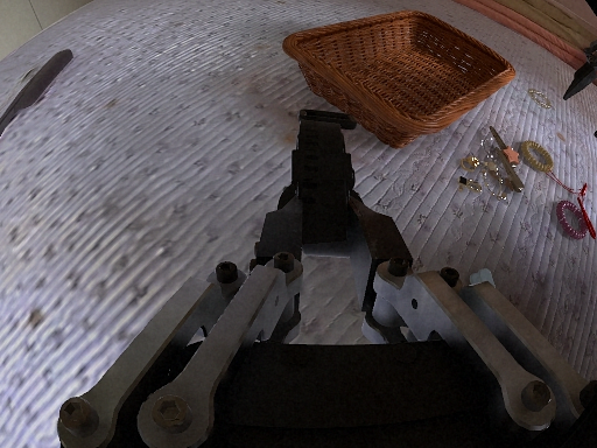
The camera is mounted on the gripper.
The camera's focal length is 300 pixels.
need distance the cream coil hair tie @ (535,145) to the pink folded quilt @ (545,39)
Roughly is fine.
approx. 26 in
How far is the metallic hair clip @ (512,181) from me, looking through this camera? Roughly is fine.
approx. 11 in
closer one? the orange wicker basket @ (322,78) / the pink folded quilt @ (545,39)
the orange wicker basket
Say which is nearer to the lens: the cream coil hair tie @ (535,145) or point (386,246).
point (386,246)
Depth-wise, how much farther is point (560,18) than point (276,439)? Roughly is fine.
approx. 17 in
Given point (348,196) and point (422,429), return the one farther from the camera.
point (348,196)
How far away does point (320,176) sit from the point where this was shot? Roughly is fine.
approx. 5 in
